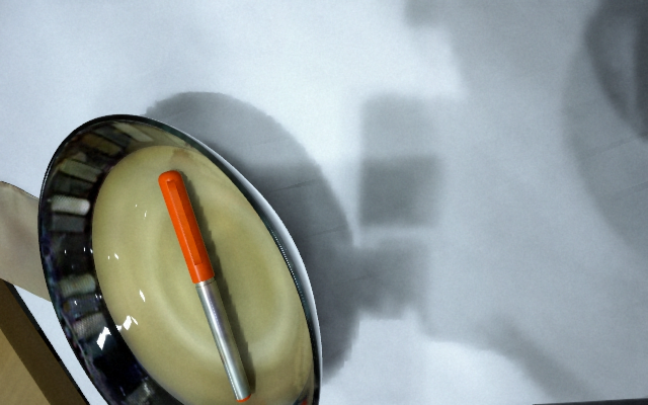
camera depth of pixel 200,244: 247 millimetres
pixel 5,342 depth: 489 millimetres
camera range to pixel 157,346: 294 millimetres
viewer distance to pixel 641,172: 158 millimetres
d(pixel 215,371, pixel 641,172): 252 millimetres
